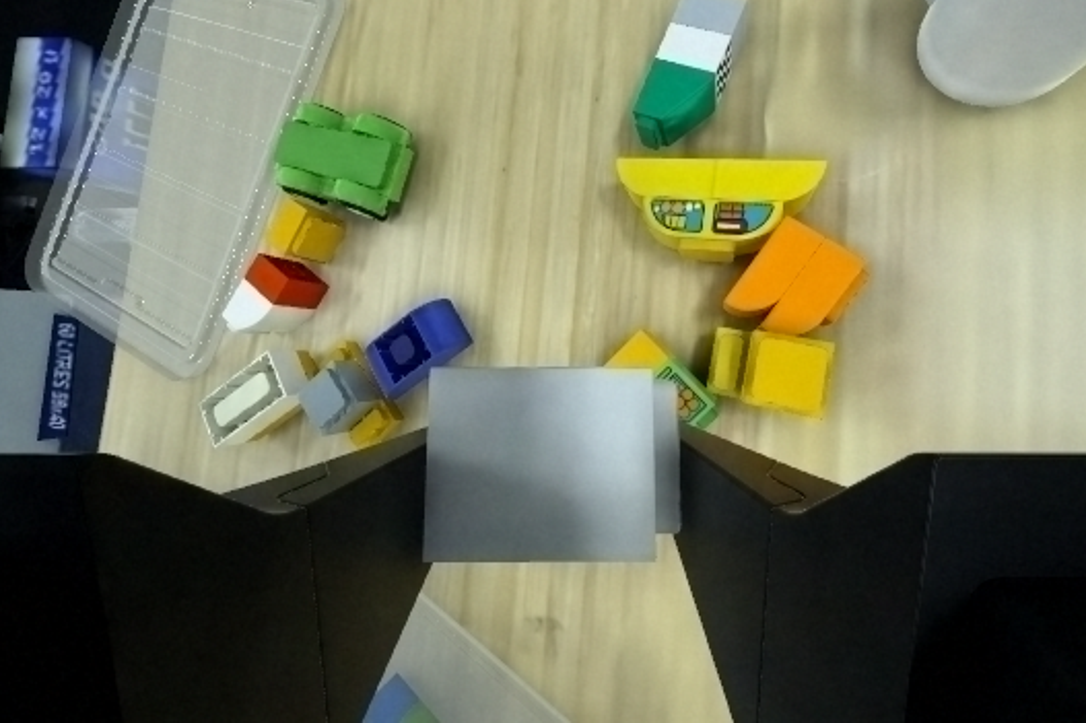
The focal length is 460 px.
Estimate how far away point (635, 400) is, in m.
0.079
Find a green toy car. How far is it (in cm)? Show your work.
Pixel: (332, 149)
Edge pixels: (330, 201), (353, 117)
Span in pixels = sqrt((353 - 330)^2 + (201 - 117)^2) = 87 px
Real span ≈ 5.6 cm
Distance from the camera = focal length * real span / span in pixels = 460 * 5.6 / 87 = 29.6 cm
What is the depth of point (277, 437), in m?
0.316
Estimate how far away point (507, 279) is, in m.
0.278
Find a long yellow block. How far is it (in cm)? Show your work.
Pixel: (734, 196)
Edge pixels: (721, 158), (721, 261)
Span in pixels = 261 - 158 = 103 px
Real span ≈ 4.8 cm
Distance from the camera = focal length * real span / span in pixels = 460 * 4.8 / 103 = 21.4 cm
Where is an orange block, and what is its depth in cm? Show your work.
Pixel: (825, 277)
Edge pixels: (756, 256), (838, 316)
Span in pixels = sqrt((838 - 756)^2 + (316 - 256)^2) = 102 px
Real span ≈ 4.3 cm
Distance from the camera = focal length * real span / span in pixels = 460 * 4.3 / 102 = 19.4 cm
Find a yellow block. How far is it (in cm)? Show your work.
Pixel: (738, 359)
Edge pixels: (711, 361), (828, 381)
Span in pixels = sqrt((828 - 711)^2 + (381 - 361)^2) = 119 px
Real span ≈ 5.2 cm
Distance from the camera = focal length * real span / span in pixels = 460 * 5.2 / 119 = 20.1 cm
